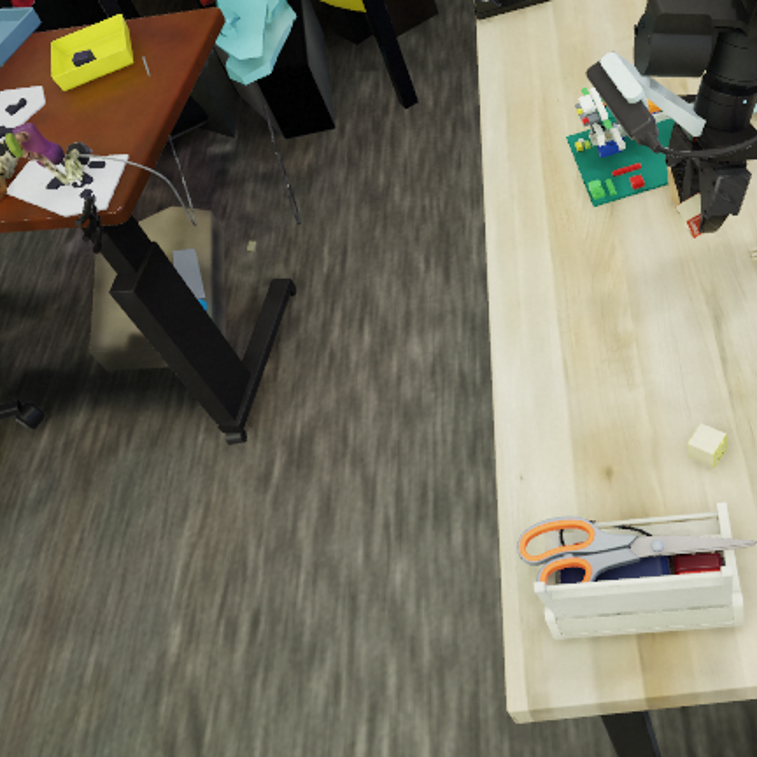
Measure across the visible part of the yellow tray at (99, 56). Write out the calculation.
Actual size ≈ 18.0 cm
Opposite edges: (50, 69), (129, 37)
Size in pixels = √((129 − 50)² + (69 − 37)²) = 85 px
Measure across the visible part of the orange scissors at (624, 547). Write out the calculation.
Actual size ≈ 22.3 cm
Opposite edges: (518, 552), (753, 541)
Size in pixels = √((753 − 518)² + (552 − 541)²) = 235 px
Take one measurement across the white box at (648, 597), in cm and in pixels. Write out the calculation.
Actual size ≈ 18.2 cm
Opposite edges: (545, 610), (739, 587)
Size in pixels = √((739 − 545)² + (610 − 587)²) = 195 px
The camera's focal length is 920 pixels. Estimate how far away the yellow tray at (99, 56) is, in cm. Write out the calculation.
Distance from the camera = focal length × actual size ÷ size in pixels = 920 × 18.0 ÷ 85 = 194.8 cm
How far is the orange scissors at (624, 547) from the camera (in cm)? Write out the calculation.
Distance from the camera = focal length × actual size ÷ size in pixels = 920 × 22.3 ÷ 235 = 87.3 cm
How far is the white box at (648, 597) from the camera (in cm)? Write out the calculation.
Distance from the camera = focal length × actual size ÷ size in pixels = 920 × 18.2 ÷ 195 = 85.9 cm
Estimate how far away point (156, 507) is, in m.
2.219
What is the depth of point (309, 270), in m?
2.597
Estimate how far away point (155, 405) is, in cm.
242.2
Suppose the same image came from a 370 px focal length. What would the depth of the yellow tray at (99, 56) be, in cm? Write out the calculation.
Distance from the camera = focal length × actual size ÷ size in pixels = 370 × 18.0 ÷ 85 = 78.4 cm
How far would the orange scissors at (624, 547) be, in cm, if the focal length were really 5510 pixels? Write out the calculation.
Distance from the camera = focal length × actual size ÷ size in pixels = 5510 × 22.3 ÷ 235 = 522.9 cm
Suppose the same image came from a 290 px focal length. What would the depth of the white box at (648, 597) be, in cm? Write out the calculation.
Distance from the camera = focal length × actual size ÷ size in pixels = 290 × 18.2 ÷ 195 = 27.1 cm
